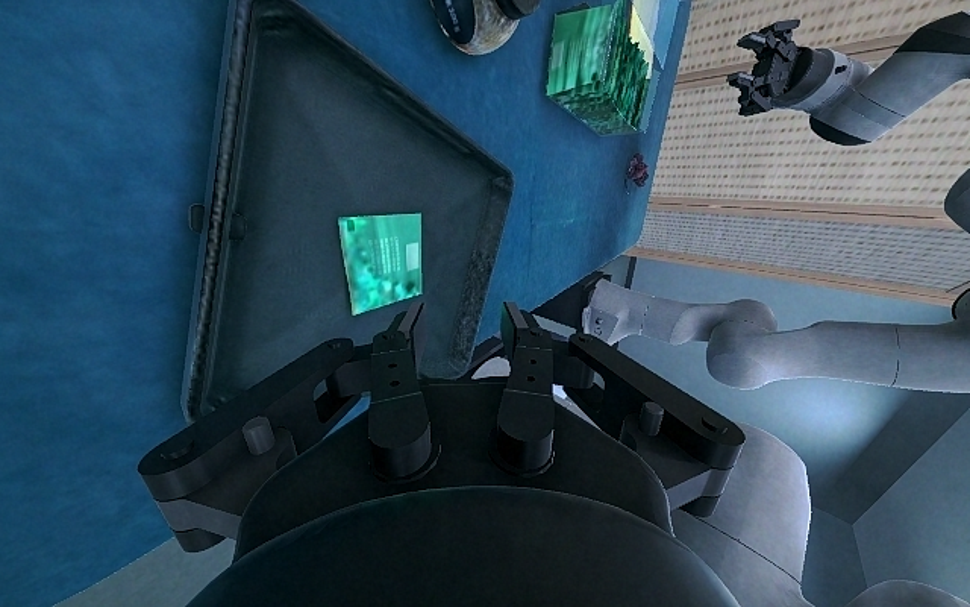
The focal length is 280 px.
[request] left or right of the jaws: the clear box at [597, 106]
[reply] Right.
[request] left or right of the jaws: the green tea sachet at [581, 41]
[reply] Right.
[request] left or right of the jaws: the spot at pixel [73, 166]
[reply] Left.
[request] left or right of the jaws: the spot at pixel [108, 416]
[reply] Left.
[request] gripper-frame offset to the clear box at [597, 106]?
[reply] 20.5 centimeters right, 19.1 centimeters up, 34.5 centimeters forward.
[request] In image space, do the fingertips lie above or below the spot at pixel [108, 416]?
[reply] Above.
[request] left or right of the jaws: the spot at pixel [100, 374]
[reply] Left.
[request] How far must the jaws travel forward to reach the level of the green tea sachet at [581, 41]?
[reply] Around 31.3 centimeters.
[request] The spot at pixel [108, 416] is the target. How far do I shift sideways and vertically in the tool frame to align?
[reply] 22.5 centimeters left, 6.5 centimeters down.
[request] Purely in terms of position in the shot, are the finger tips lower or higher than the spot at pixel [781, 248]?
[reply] Lower.
